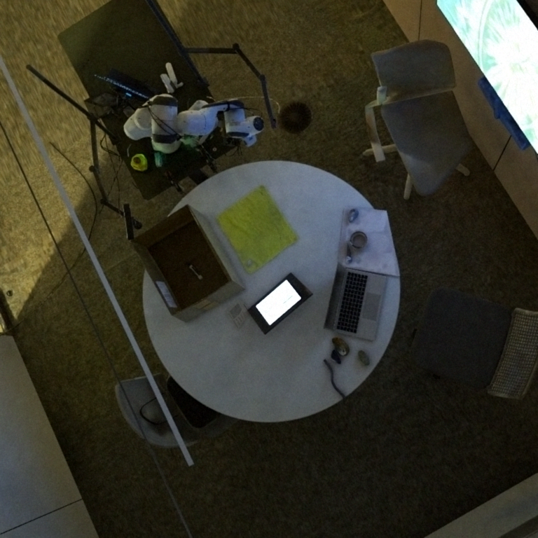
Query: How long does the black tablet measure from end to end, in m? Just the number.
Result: 0.31
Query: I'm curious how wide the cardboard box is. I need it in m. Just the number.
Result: 0.40
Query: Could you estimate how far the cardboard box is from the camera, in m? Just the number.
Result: 3.48
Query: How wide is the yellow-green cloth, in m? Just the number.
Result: 0.31
